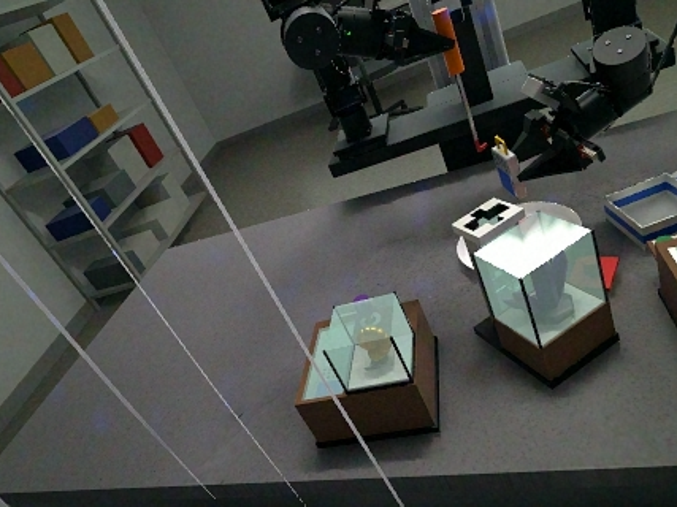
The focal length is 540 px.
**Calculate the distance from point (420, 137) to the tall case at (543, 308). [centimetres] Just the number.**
60.6

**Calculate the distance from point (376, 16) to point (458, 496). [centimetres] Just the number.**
57.6

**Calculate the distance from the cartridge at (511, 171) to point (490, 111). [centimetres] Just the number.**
34.2

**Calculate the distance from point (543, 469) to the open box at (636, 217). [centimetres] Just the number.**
43.5

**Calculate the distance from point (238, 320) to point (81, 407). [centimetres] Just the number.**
32.8

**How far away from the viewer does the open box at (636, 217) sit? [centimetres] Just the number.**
79.4

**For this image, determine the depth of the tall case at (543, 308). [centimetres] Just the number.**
56.9

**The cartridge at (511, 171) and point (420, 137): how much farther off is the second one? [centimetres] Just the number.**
34.3

